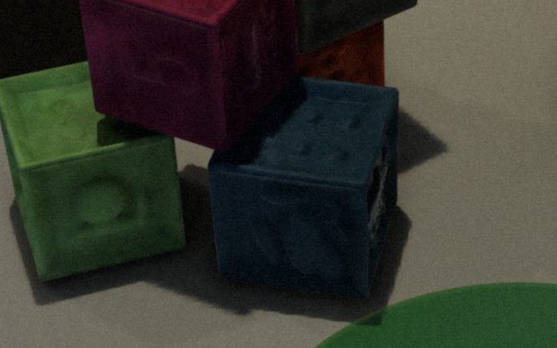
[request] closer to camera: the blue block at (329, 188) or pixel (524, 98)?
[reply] The blue block at (329, 188).
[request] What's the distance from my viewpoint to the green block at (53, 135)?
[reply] 59.3 centimeters.
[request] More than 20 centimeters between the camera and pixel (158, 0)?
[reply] Yes.
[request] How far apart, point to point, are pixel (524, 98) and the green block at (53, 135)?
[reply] 19.8 centimeters.
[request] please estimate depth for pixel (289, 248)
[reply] 58.8 centimeters.
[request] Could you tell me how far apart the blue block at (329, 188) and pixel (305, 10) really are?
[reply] 7.1 centimeters.
